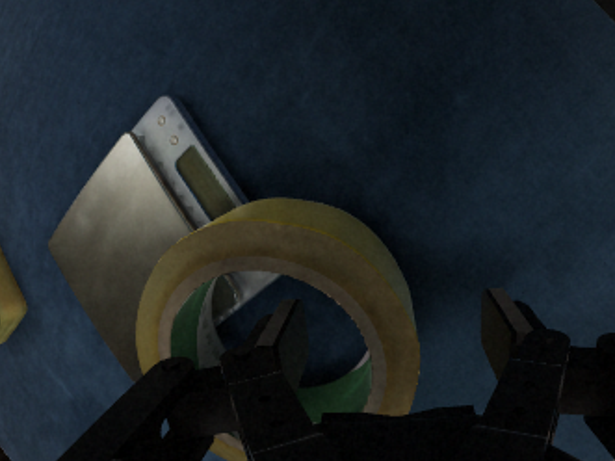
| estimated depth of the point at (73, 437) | 30 centimetres. |
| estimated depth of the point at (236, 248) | 14 centimetres. |
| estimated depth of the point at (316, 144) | 19 centimetres. |
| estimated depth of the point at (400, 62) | 17 centimetres. |
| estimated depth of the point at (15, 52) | 25 centimetres. |
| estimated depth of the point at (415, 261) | 18 centimetres. |
